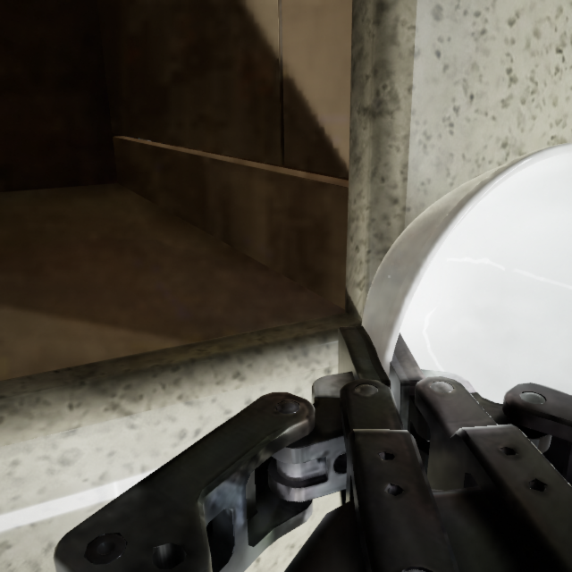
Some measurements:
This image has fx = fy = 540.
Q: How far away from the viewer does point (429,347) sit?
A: approx. 22.4 centimeters
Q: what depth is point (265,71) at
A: approx. 37.2 centimeters
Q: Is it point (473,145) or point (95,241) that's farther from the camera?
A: point (95,241)
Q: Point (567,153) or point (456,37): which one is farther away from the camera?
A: point (456,37)
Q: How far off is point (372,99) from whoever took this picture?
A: approx. 21.2 centimeters
